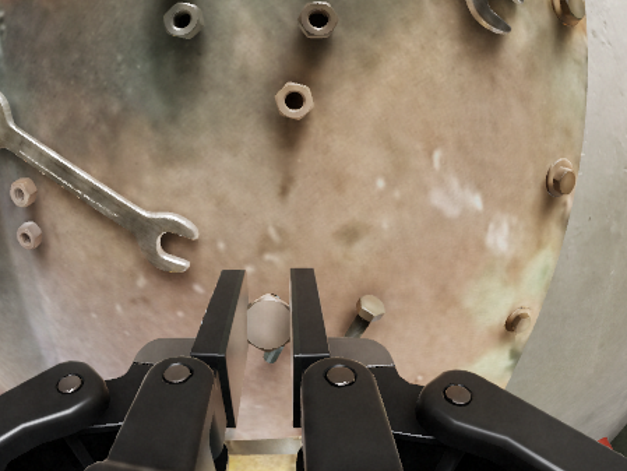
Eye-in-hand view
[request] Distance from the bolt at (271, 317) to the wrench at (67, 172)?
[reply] Roughly 131mm.
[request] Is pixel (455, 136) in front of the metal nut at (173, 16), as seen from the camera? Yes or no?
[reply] no
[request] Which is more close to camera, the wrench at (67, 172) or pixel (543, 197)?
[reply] Closer: the wrench at (67, 172)
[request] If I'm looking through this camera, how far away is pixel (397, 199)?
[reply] Somewhere near 160mm.
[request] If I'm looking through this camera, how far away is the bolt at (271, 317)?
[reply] I'd estimate 88mm.
